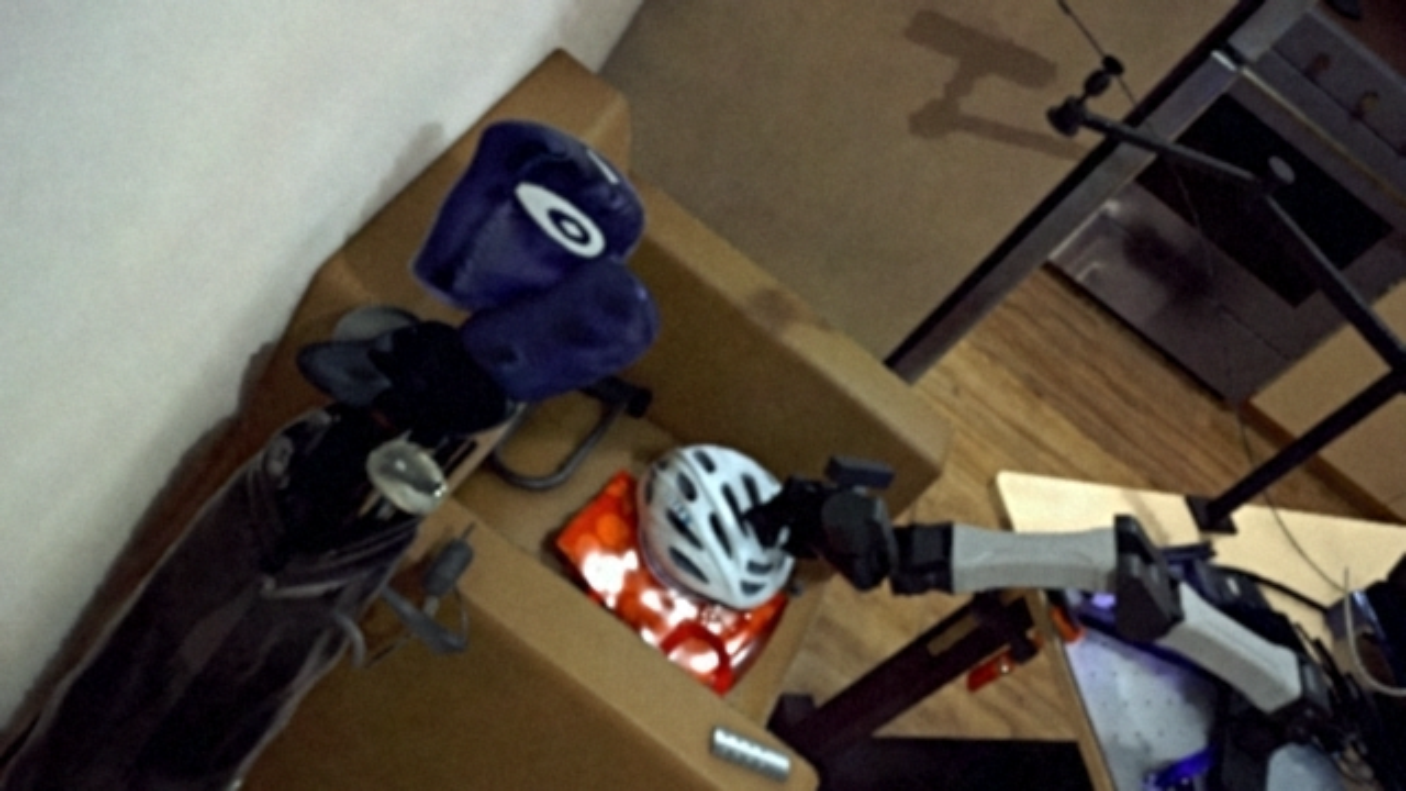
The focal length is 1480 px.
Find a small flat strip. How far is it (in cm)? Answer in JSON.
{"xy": [761, 754], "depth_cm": 155.9}
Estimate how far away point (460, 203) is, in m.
1.34
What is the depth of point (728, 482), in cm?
190.2
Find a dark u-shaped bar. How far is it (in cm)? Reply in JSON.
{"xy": [607, 390], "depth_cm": 210.0}
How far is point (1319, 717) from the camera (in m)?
1.76
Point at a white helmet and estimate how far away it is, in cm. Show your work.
Pixel: (717, 493)
Opposite edges: (696, 446), (735, 610)
Apparent size = sqrt((735 - 696)^2 + (610 - 446)^2) = 169 px
Actual size: about 22.5 cm
Depth = focal length * actual size / apparent size = 1480 * 22.5 / 169 = 197.0 cm
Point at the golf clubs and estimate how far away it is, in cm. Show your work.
Pixel: (491, 238)
Opposite edges: (334, 517), (620, 173)
Apparent size = sqrt((620 - 334)^2 + (517 - 173)^2) = 447 px
Actual size: about 43.4 cm
Depth = focal length * actual size / apparent size = 1480 * 43.4 / 447 = 143.7 cm
